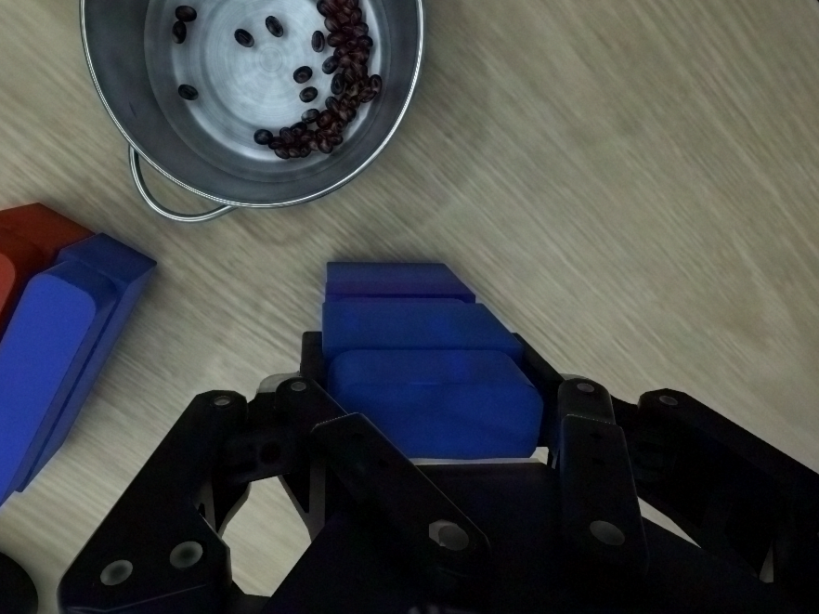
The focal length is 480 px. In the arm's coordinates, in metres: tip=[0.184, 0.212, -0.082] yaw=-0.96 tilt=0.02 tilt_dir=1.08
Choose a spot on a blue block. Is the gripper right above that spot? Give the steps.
Blue block: pixel (67, 308)
Where the gripper would land: (404, 341)
Gap right in the image ≈ -0.134 m
Gap up in the image ≈ 0.006 m
Image right, in the arm's axes = (cos(yaw), sin(yaw)) = (cos(-0.96), sin(-0.96)) = (0.574, -0.819)
Image up, in the arm's axes = (-sin(yaw), cos(yaw)) = (0.819, 0.574)
Move = gap right · image right + gap up · image up = -0.134 · (0.574, -0.819) + 0.006 · (0.819, 0.574) = (-0.072, 0.113) m
Target = tip + move = (0.184, 0.212) + (-0.072, 0.113) = (0.112, 0.325) m
Distance to move = √((-0.072)² + 0.113²) = 0.134 m
Lined up (within 0.02 m)? 0.134 ≥ 0.02, so no
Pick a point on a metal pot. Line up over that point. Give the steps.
Metal pot: pixel (144, 97)
Where the gripper would land: (404, 341)
Gap right in the image ≈ -0.108 m
Gap up in the image ≈ 0.088 m
Image right, in the arm's axes = (cos(yaw), sin(yaw)) = (cos(-0.96), sin(-0.96)) = (0.574, -0.819)
Image up, in the arm's axes = (-sin(yaw), cos(yaw)) = (0.819, 0.574)
Move = gap right · image right + gap up · image up = -0.108 · (0.574, -0.819) + 0.088 · (0.819, 0.574) = (0.010, 0.139) m
Target = tip + move = (0.184, 0.212) + (0.010, 0.139) = (0.194, 0.351) m
Distance to move = √(0.010² + 0.139²) = 0.139 m
Already lined up (within 0.02 m)? 0.139 ≥ 0.02, so no
